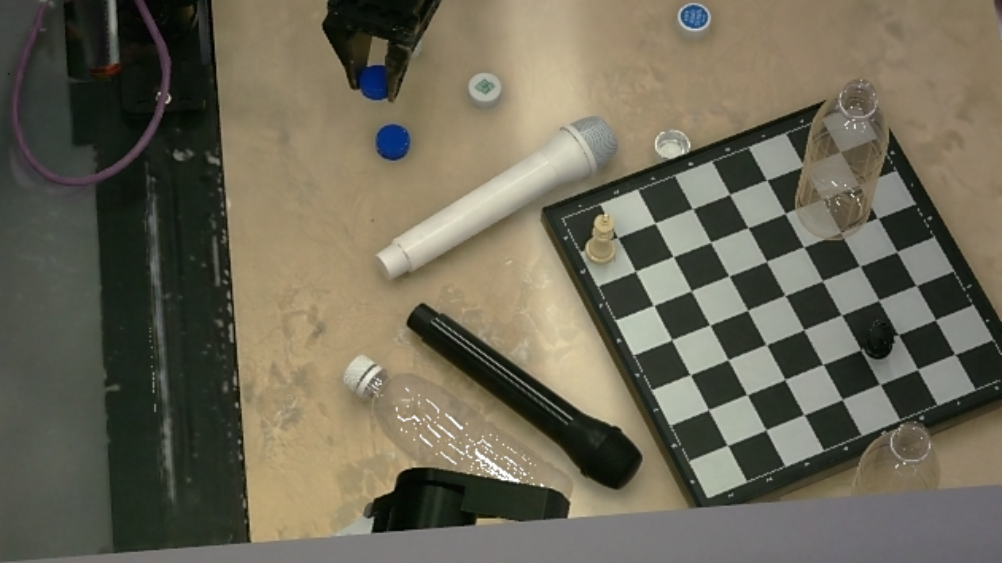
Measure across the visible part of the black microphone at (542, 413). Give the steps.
True span ≈ 23.8 cm
Edges: (405, 324), (636, 474)
Span in pixels = √((636 - 405)² + (474 - 324)²) = 275 px
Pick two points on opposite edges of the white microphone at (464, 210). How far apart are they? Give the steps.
True span ≈ 23.3 cm
Edges: (375, 258), (612, 132)
Span in pixels = √((612 - 375)² + (258 - 132)²) = 268 px
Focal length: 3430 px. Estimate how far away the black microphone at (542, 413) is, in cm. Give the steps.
Distance from the camera = focal length · true span / span in pixels = 3430 · 23.8 / 275 = 296.9 cm
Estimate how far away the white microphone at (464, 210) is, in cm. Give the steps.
Distance from the camera = focal length · true span / span in pixels = 3430 · 23.3 / 268 = 298.2 cm
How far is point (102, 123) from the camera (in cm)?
298.2
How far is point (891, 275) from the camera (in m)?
2.911
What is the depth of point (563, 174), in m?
2.938
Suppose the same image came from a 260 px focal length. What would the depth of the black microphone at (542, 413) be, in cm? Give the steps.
Distance from the camera = focal length · true span / span in pixels = 260 · 23.8 / 275 = 22.5 cm
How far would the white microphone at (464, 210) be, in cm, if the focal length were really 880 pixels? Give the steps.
Distance from the camera = focal length · true span / span in pixels = 880 · 23.3 / 268 = 76.5 cm
